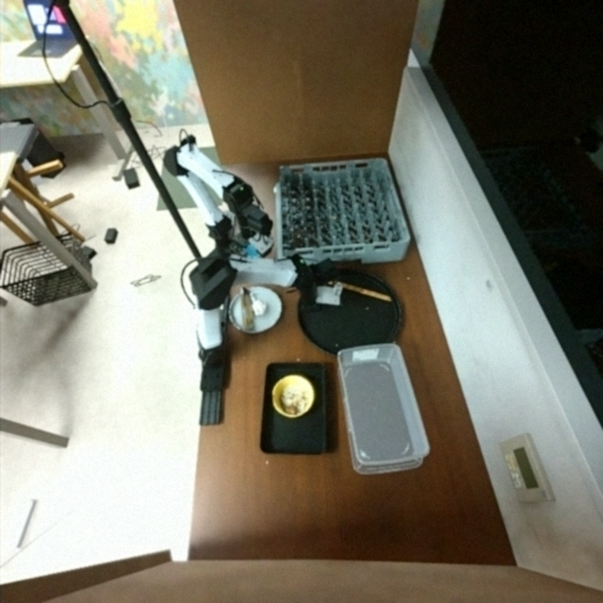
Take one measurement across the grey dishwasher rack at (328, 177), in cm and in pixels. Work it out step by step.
True size ~ 50.7 cm
Edge pixels: (277, 218), (401, 208)
Size in the image = sqrt((401 - 277)**2 + (218 - 208)**2) = 124 px
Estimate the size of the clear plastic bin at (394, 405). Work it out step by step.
True size ~ 32.6 cm
Edge pixels: (371, 345), (395, 462)
Size in the image = sqrt((395 - 371)**2 + (462 - 345)**2) = 119 px
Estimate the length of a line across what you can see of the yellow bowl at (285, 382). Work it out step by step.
True size ~ 11.9 cm
Edge pixels: (273, 396), (312, 396)
Size in the image = 312 - 273 = 39 px
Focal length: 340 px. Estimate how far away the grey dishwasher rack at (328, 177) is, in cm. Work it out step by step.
Depth = focal length * true size / size in the image = 340 * 50.7 / 124 = 139.0 cm
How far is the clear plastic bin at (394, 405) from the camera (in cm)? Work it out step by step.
Depth = focal length * true size / size in the image = 340 * 32.6 / 119 = 93.1 cm
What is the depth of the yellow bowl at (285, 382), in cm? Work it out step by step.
Depth = focal length * true size / size in the image = 340 * 11.9 / 39 = 103.7 cm
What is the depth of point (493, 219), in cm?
88.8
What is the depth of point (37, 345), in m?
2.04
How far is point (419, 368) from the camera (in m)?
1.08
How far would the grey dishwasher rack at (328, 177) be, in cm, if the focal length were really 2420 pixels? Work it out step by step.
Depth = focal length * true size / size in the image = 2420 * 50.7 / 124 = 989.5 cm
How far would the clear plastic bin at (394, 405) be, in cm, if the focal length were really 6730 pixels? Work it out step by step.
Depth = focal length * true size / size in the image = 6730 * 32.6 / 119 = 1843.7 cm
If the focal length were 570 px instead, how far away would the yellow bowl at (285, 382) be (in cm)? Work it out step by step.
Depth = focal length * true size / size in the image = 570 * 11.9 / 39 = 173.9 cm
